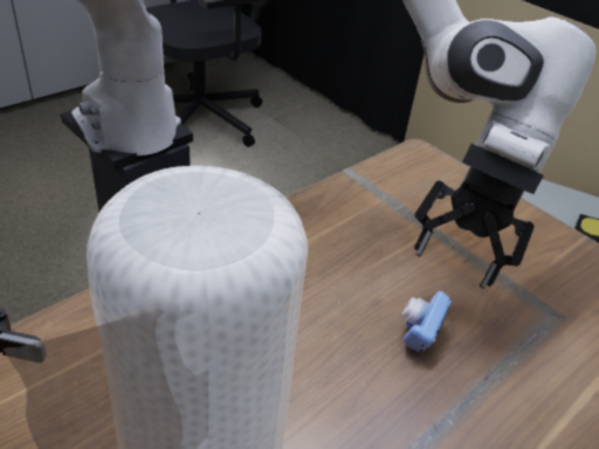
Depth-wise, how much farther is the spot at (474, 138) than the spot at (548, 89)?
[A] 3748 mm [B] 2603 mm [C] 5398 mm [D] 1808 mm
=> D
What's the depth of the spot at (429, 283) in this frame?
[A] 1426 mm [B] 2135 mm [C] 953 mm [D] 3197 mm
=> C
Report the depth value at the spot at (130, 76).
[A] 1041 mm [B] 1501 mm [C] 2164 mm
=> A
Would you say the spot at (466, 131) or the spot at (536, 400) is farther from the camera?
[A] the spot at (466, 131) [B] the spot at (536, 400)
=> A
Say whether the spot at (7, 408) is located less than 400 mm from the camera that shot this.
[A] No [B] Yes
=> A
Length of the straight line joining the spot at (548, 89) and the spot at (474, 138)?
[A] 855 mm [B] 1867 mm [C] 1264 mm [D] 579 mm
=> B
